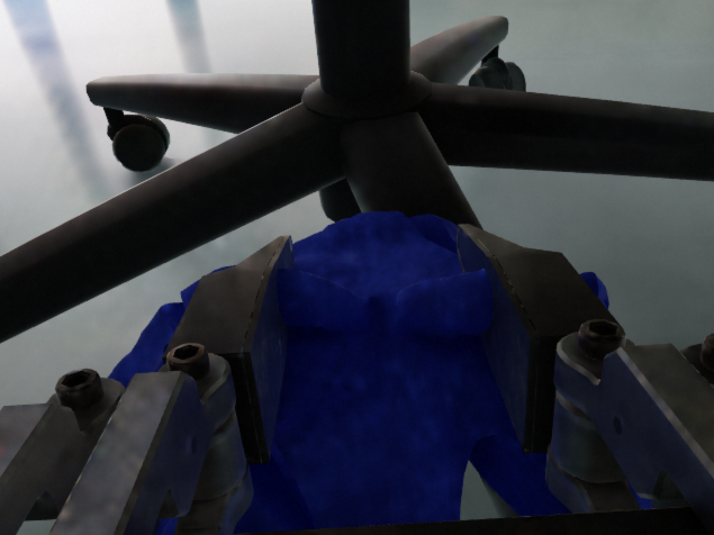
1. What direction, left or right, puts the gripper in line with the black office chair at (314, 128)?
left
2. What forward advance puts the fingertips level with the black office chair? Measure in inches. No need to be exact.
8
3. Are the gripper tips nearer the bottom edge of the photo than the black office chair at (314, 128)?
yes
